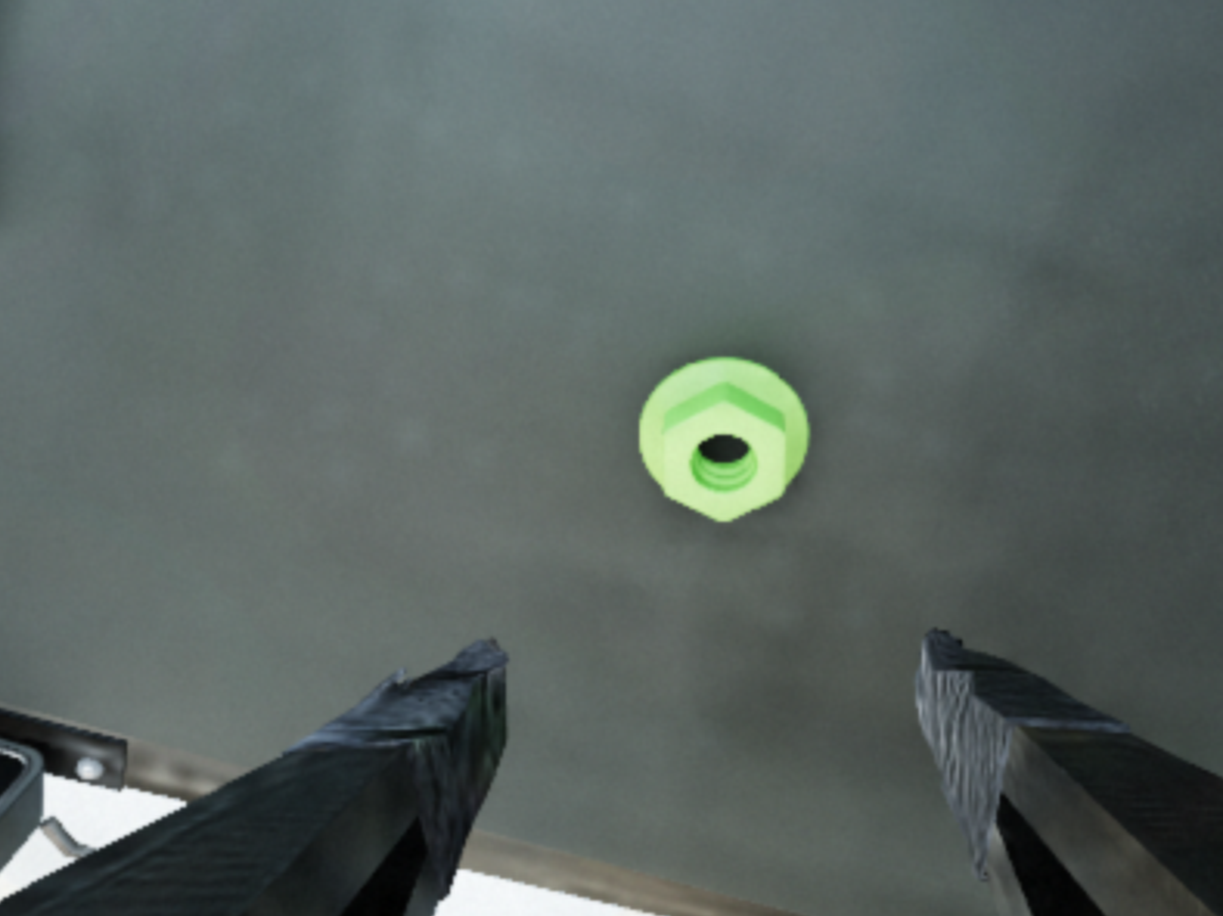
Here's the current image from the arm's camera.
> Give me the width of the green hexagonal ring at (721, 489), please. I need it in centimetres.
3.4 cm
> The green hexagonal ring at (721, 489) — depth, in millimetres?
168 mm
